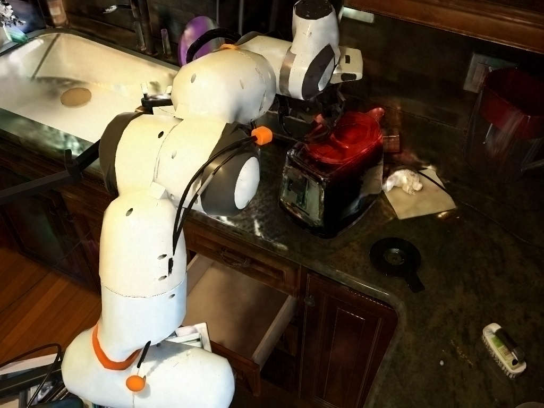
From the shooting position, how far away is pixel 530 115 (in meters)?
1.268

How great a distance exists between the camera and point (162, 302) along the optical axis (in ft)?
2.283

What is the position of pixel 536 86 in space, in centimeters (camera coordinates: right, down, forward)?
(64.7, -28.7, 136.8)

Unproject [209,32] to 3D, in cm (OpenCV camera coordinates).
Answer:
(-12.3, -33.7, 109.7)

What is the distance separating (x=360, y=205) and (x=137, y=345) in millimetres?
757

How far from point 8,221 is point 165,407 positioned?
161.3 centimetres

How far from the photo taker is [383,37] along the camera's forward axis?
1.532 m

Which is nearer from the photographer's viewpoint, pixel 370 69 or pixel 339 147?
pixel 339 147

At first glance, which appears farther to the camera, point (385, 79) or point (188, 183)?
point (385, 79)

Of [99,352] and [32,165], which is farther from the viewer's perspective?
[32,165]

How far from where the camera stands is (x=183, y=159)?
2.201ft

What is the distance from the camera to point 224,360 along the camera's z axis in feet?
2.660

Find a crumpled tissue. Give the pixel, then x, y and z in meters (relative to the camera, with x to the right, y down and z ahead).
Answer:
[411, 176], at (0.361, -0.072, 1.445)

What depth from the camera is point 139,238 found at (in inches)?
25.52

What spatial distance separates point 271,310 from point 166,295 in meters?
0.934

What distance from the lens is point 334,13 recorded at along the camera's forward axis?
1.006m

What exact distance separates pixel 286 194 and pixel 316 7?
483mm

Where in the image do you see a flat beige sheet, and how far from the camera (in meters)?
(434, 197), 1.428 meters

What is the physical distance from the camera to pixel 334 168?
1.239 meters
